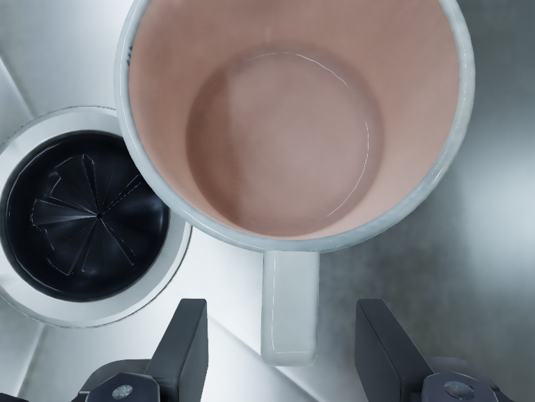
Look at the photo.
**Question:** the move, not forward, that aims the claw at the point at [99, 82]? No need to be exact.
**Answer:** Correction is 9 cm to the left and 8 cm up.

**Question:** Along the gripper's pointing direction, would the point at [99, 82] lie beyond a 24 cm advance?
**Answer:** No

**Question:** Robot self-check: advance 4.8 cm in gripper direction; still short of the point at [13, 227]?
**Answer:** Yes

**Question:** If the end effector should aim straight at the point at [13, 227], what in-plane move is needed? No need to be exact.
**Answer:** 14 cm to the left and 1 cm up in the gripper's own frame.

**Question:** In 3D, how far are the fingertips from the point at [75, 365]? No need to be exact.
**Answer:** That's about 14 cm.

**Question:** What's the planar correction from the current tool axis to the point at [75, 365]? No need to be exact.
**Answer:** To center the point at [75, 365] on the tool axis, the gripper moves 10 cm to the left and 6 cm down.

